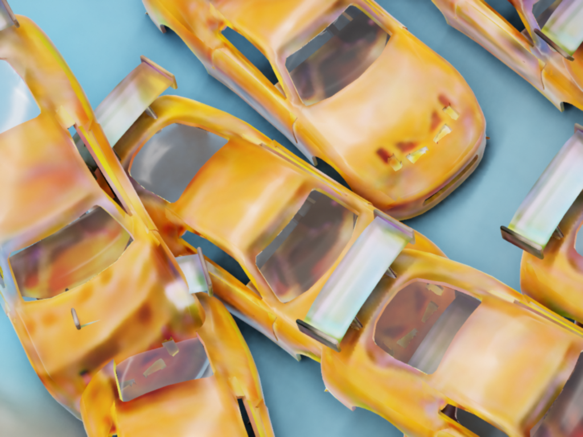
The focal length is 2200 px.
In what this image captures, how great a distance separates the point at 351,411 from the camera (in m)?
0.680

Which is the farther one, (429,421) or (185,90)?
(185,90)

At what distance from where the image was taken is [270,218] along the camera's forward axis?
67.5 centimetres

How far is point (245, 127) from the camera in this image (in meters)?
0.704

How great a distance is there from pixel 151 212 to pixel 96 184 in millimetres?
34

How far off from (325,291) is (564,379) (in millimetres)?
73

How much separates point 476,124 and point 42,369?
0.160 metres

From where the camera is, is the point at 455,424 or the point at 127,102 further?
the point at 127,102

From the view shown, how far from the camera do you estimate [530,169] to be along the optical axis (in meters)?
0.717

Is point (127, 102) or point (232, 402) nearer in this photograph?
point (232, 402)

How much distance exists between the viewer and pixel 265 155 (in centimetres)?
68.7

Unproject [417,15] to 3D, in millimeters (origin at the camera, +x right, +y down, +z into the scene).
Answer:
(43, -69, 748)

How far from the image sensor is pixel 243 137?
2.283 ft

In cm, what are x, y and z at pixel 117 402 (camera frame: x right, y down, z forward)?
(-5.2, 5.5, 65.3)

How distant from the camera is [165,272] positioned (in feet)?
2.180

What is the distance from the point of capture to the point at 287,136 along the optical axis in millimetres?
725

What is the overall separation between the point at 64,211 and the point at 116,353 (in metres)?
0.046

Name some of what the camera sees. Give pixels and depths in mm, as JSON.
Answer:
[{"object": "toy car shell", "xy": [501, 380], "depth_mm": 620}]
